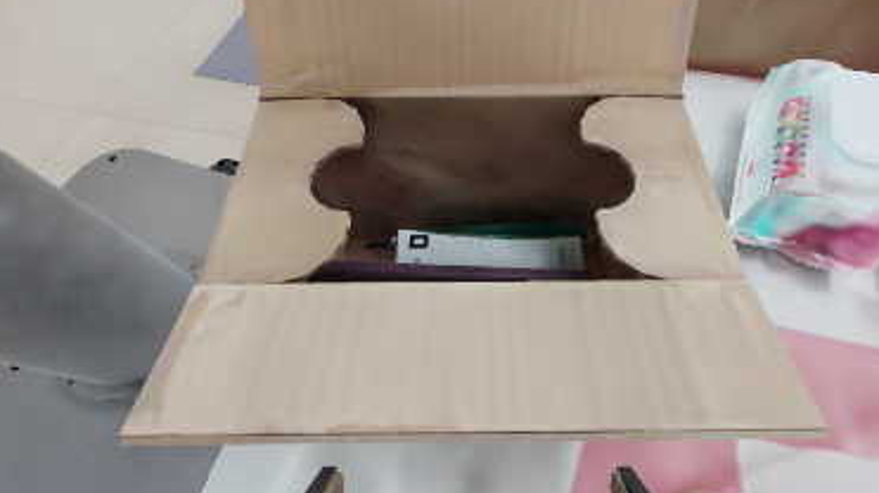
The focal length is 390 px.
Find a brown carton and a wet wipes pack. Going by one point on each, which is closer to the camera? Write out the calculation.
Brown carton: pixel (373, 103), depth ≈ 19.4 cm
Wet wipes pack: pixel (797, 200), depth ≈ 26.5 cm
Compare the depths: 19.4 < 26.5
Answer: brown carton
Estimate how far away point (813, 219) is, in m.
0.27
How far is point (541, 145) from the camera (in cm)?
22.1
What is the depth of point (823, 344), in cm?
28.0
